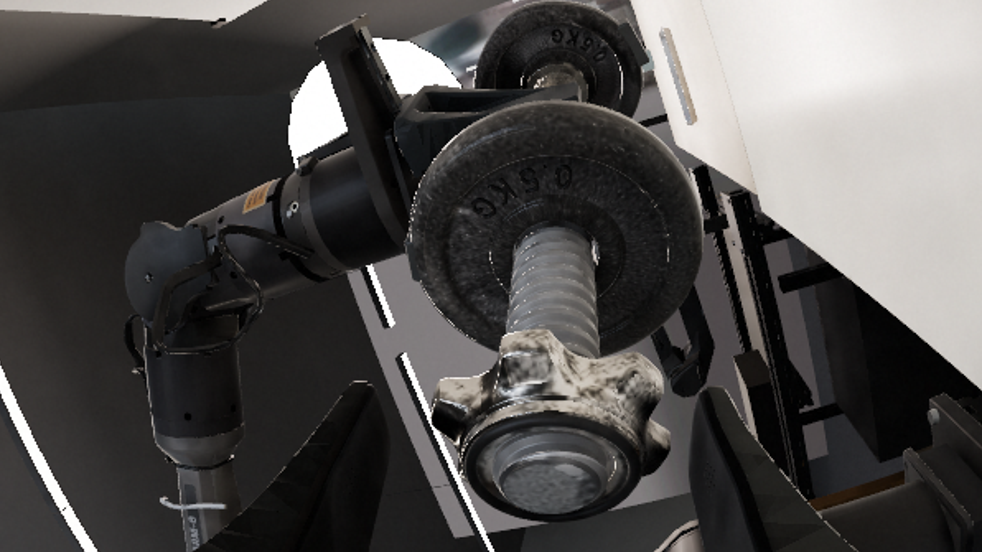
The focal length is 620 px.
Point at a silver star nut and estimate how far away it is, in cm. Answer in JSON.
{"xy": [613, 411], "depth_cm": 12.1}
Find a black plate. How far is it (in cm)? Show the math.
Pixel: (480, 211)
Edges: (410, 220), (703, 234)
Span in the image = √((703 - 410)² + (234 - 220)²) = 293 px
Real span ≈ 8.9 cm
Depth = focal length · real span / span in the image = 620 · 8.9 / 293 = 18.8 cm
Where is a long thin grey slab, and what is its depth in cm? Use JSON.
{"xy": [674, 78], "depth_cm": 141.3}
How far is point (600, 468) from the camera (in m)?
0.12
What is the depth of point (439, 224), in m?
0.18
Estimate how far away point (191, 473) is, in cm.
30.0
